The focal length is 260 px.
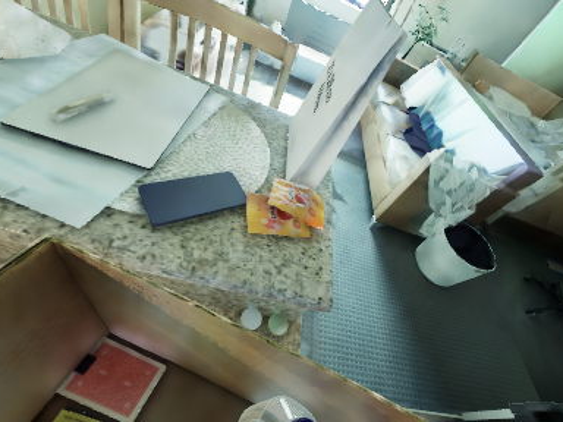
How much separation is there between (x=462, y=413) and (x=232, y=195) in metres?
1.719

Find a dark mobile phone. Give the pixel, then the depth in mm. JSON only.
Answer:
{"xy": [162, 195], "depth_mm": 400}

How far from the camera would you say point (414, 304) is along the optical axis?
1644 millimetres

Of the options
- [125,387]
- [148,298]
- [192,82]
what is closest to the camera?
[148,298]

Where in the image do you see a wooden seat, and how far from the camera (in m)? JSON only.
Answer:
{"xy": [257, 38], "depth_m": 0.776}

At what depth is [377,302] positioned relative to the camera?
1566 mm

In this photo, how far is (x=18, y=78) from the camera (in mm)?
462

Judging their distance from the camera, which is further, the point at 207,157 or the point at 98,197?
the point at 207,157

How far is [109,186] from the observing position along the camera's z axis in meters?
0.389

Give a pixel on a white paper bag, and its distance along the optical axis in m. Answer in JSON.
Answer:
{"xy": [308, 167], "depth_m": 0.500}

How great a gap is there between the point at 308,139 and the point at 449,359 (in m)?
1.697

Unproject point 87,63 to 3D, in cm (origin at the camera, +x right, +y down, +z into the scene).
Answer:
(-37.2, -28.7, 54.2)

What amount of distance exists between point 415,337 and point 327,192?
141.9 cm

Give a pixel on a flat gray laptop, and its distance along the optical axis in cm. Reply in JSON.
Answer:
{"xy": [140, 100], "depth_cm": 50.9}

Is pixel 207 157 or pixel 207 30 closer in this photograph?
pixel 207 157

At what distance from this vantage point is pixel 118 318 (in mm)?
311

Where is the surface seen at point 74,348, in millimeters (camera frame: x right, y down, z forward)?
(-228, 152, 313)

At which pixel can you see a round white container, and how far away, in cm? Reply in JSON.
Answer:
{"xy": [462, 261], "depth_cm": 154.0}

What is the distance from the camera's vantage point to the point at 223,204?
1.393ft

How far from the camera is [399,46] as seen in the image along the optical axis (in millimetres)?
323

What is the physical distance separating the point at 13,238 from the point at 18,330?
0.173 metres

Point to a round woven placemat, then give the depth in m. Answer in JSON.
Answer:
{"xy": [229, 129], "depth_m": 0.561}

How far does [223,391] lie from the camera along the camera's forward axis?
379mm
